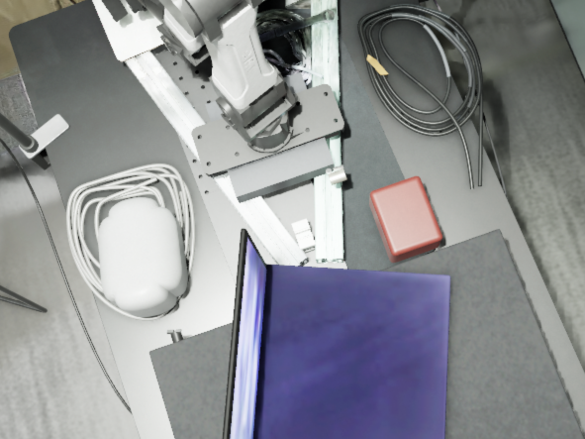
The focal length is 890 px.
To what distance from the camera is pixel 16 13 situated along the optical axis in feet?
6.667

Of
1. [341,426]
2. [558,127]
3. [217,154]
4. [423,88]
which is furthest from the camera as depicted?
[558,127]

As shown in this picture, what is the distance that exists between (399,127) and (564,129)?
1.064 m

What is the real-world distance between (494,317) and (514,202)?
1.123 metres

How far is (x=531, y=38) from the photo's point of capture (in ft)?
7.447

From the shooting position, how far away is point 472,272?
1124mm

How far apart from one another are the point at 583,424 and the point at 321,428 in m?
0.375

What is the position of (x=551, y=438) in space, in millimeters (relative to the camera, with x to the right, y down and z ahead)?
(316, 266, 1075)

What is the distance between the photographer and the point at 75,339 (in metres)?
2.161

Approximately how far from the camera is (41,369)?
2150mm

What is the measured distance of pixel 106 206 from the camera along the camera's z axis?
129.9cm

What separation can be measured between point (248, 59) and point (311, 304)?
32.5cm

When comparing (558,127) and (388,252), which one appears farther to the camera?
(558,127)

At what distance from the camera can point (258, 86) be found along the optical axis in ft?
3.401

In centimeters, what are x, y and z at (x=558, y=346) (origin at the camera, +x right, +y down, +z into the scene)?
(36.7, 17.5, 121.5)

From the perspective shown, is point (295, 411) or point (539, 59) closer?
point (295, 411)

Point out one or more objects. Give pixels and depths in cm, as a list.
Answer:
- black strap (297, 25): 128.6 cm
- cable coil (74, 210): 128.4 cm
- red box (398, 214): 118.9 cm
- white rounded box (140, 223): 118.9 cm

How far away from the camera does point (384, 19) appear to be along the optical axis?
132.1cm
